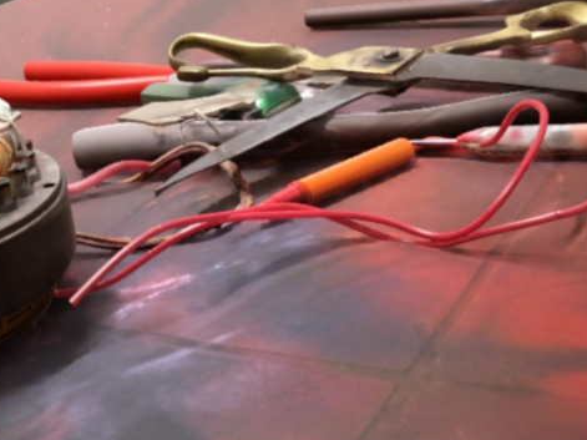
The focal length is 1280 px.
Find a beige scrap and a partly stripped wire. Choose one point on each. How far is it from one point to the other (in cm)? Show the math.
Beige scrap: pixel (165, 115), depth ≈ 53.4 cm
Partly stripped wire: pixel (105, 173), depth ≈ 51.4 cm
Difference in the image plane ≈ 3.5 cm
Depth difference = 53.4 - 51.4 = 2.0 cm
Straight-line distance = √(difference in the image plane² + depth difference²) = √(3.5² + 2.0²) = 4.0 cm
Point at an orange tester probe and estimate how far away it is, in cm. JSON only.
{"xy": [329, 176], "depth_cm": 47.2}
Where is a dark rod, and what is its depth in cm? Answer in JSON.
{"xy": [403, 10], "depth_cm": 67.2}
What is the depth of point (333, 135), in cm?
50.7
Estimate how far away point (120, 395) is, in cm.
36.5
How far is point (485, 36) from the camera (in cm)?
54.4
